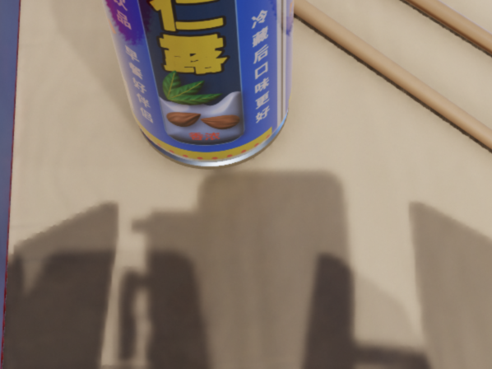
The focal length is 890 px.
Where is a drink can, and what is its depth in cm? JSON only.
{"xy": [201, 50], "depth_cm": 22.2}
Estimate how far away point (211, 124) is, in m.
0.252
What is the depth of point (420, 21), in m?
0.308
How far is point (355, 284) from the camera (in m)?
0.258
